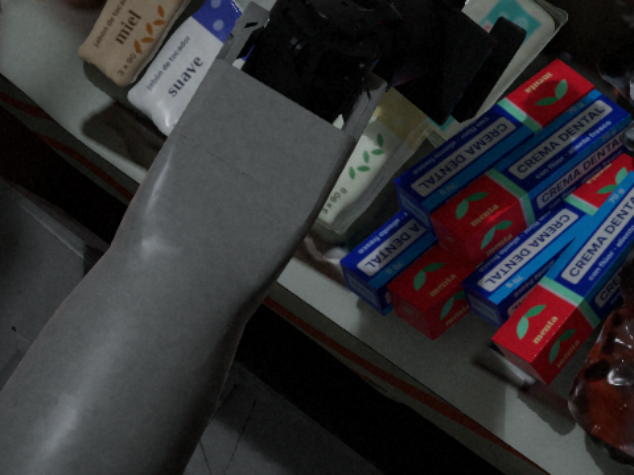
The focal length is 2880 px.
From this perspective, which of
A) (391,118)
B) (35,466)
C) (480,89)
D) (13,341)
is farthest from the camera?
(13,341)

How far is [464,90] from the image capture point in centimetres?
172.8

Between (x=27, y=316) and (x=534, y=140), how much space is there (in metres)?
0.573

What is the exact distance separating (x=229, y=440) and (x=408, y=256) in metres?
0.423

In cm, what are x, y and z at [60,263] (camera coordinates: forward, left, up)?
(227.3, 20.3, -2.0)

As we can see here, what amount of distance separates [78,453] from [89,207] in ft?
3.522

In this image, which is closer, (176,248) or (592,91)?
(176,248)

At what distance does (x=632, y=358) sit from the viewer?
1.786 metres

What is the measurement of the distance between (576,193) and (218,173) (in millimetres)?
372

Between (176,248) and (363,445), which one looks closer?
(176,248)

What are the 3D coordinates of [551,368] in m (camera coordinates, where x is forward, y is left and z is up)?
(1.798, -0.146, -0.082)

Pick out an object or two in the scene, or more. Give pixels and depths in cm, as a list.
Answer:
- beige soap pack [122, 32]: 191.3 cm
- toothpaste carton [564, 170]: 183.3 cm

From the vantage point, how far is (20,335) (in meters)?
2.271

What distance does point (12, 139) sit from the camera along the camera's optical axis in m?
2.555

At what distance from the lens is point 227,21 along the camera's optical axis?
75.10 inches

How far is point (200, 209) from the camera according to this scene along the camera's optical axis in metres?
1.539

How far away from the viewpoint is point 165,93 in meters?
1.910

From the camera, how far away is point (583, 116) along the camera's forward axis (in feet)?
6.083
